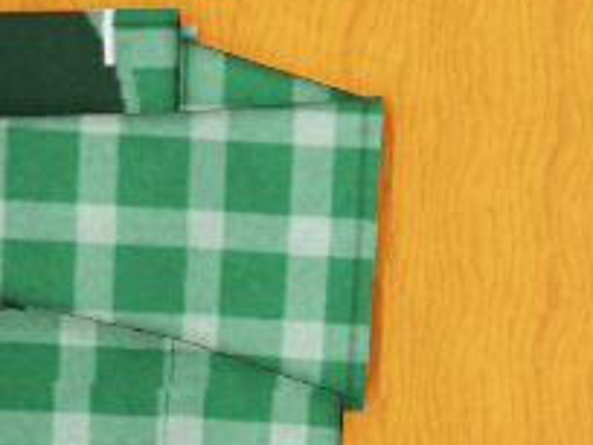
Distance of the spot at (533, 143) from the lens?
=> Estimated at 16.3 inches.
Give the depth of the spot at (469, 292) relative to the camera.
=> That's 16.5 inches.
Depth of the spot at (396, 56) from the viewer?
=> The depth is 16.6 inches.
